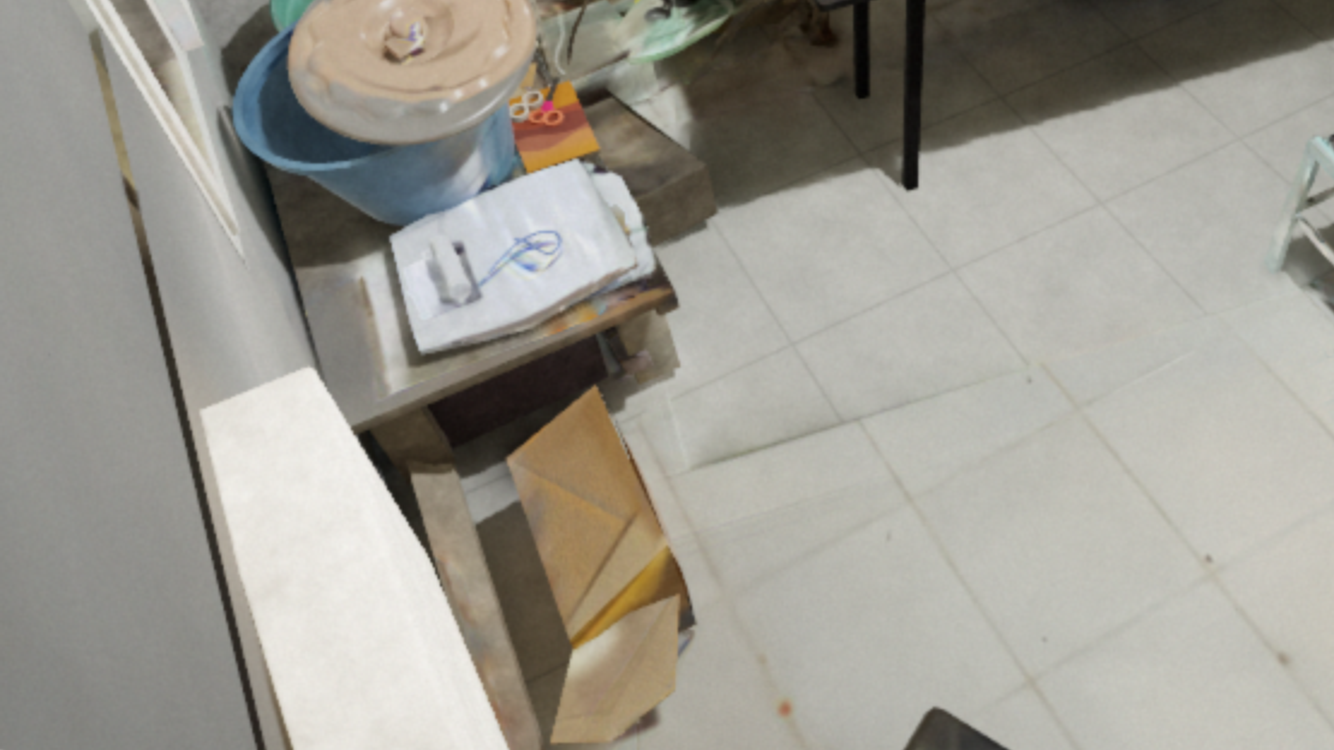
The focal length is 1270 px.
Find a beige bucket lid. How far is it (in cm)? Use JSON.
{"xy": [376, 99], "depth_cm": 208.3}
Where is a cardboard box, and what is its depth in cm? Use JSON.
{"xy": [575, 501], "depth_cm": 213.5}
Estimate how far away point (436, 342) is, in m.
2.15
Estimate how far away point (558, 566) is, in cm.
209.9
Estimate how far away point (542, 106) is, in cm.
254.0
